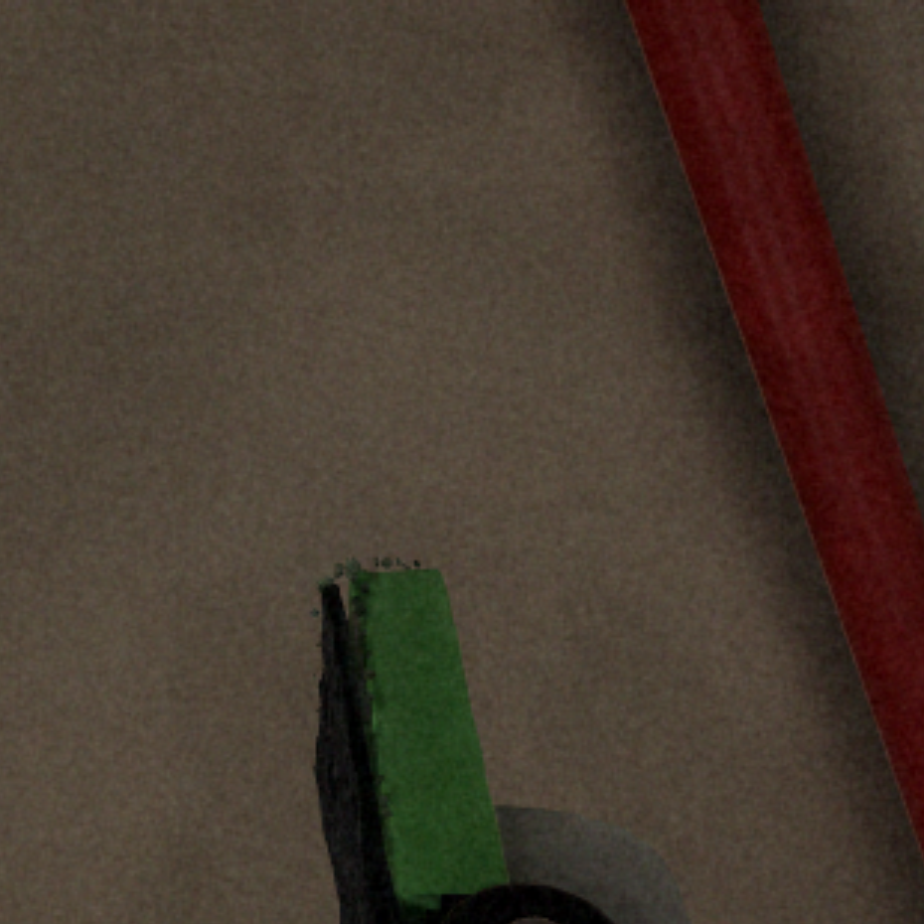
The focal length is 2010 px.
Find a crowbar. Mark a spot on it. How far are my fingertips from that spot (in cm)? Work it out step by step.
Where the fingertips would meet: pixel (99, 669), depth ≈ 16.2 cm
Crowbar: pixel (916, 639), depth ≈ 21.8 cm
Forward = object depth - fingertip depth = 21.8 - 16.2 = 5.6 cm
Right of the fingertips ≈ 8.6 cm
Down from the fingertips ≈ 0.0 cm
Total distance = √(forward² + right² + down²) = √(5.6² + 8.6² + 0.0²) = 10.3 cm
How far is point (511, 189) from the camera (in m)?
0.205
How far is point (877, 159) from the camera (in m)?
0.204
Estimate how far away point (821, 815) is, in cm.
24.3
